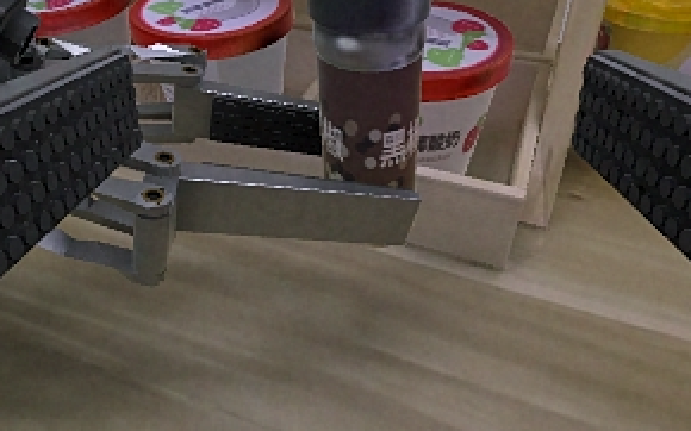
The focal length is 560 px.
please estimate depth for the spot at <461, 36>
Give it in cm.
Answer:
29.6 cm.
What is the depth value of the spot at <29, 239>, in cm?
Answer:
7.9 cm.
For my depth test, please say which of the spot at <611, 170> and the spice jar seen at <360, 105> is the farther object.
Answer:
The spice jar seen at <360, 105>.
Between the spice jar seen at <360, 105> and the spot at <351, 36>, how far is it, in cm?
Answer:
2.3 cm.
